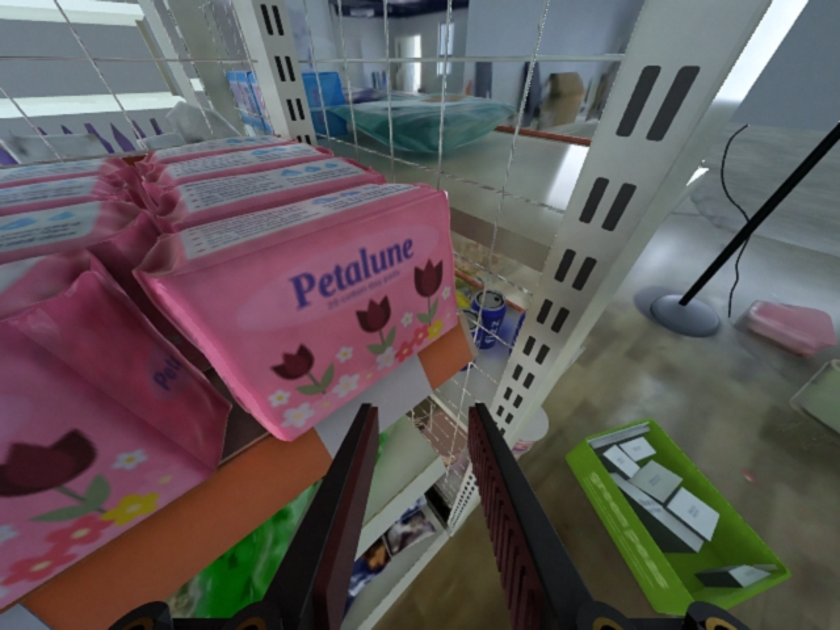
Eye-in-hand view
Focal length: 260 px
- left/right distance from the fingertips to the teal bag near x=473, y=121
[cm] Return JSON. Count right as positive.
- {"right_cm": 5}
- left/right distance from the fingertips to the pink pad pack near x=348, y=301
[cm] Return JSON. Count right as positive.
- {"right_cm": -3}
- left/right distance from the fingertips to pixel x=557, y=326
[cm] Return JSON. Positive means right.
- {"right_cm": 8}
- left/right distance from the fingertips to pixel x=326, y=383
[cm] Return JSON. Use signs: + is right.
- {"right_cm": -5}
